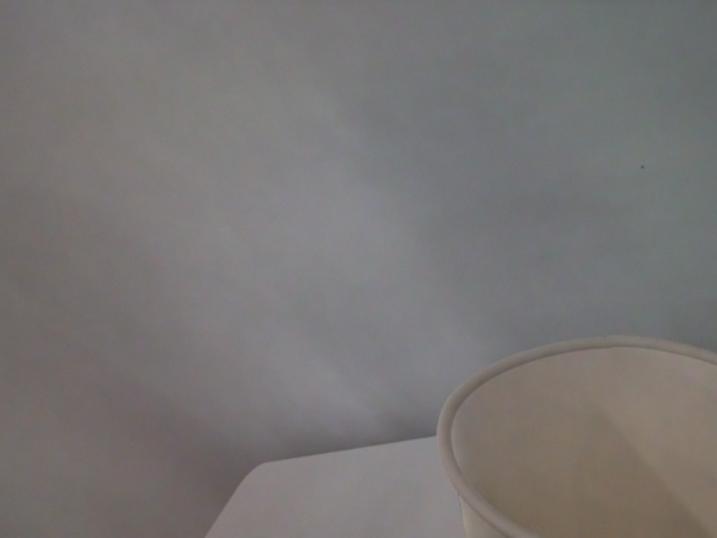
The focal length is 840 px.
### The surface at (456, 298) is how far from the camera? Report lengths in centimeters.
59.5 cm

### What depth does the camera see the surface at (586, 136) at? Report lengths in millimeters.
450 mm

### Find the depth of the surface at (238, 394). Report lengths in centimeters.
86.8 cm

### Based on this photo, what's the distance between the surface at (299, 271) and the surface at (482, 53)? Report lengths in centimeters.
27.2 cm

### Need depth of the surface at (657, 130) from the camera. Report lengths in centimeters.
42.7 cm

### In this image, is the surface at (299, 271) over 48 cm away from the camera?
yes

